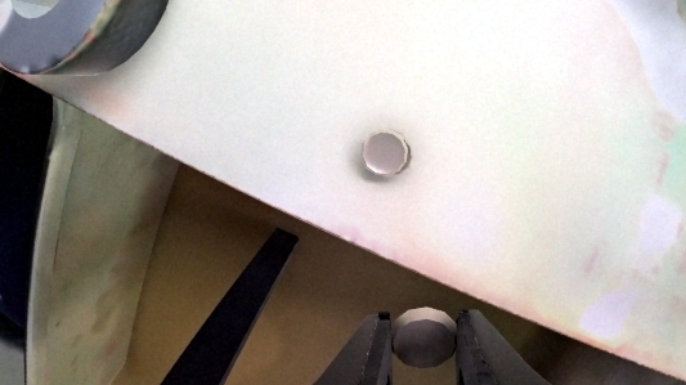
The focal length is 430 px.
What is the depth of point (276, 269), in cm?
74.5
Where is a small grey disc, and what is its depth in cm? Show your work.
Location: (415, 328)
Endpoints: (391, 337), (456, 337)
Size in the image = 456 - 391 = 65 px
True size ~ 1.5 cm
Depth = focal length * true size / size in the image = 430 * 1.5 / 65 = 9.9 cm
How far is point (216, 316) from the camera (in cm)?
53.4
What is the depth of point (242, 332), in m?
0.53
